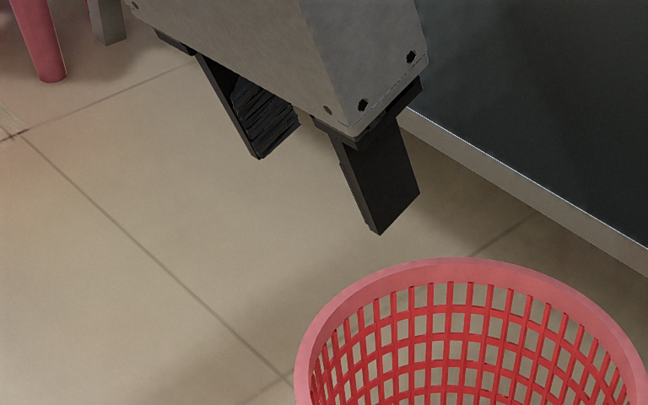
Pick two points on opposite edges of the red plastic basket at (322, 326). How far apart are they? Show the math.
Physical size ~ 22.8 cm
Opposite edges: (306, 330), (623, 330)
Size in the image = 623 - 306 = 317 px
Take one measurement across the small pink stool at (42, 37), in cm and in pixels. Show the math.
Physical size ~ 4.7 cm
Opposite edges: (26, 44), (56, 32)
Size in the image = sqrt((56 - 26)**2 + (44 - 32)**2) = 32 px
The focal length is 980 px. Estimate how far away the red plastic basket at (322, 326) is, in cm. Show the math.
Depth = focal length * physical size / size in the image = 980 * 22.8 / 317 = 70.5 cm
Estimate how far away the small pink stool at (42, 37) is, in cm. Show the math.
Depth = focal length * physical size / size in the image = 980 * 4.7 / 32 = 143.9 cm
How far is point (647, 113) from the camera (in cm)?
101.2
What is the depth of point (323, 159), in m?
1.319
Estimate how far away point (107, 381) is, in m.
1.017
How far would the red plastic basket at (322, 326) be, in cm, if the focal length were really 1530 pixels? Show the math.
Depth = focal length * physical size / size in the image = 1530 * 22.8 / 317 = 110.0 cm
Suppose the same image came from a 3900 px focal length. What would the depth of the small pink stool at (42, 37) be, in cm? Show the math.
Depth = focal length * physical size / size in the image = 3900 * 4.7 / 32 = 572.8 cm
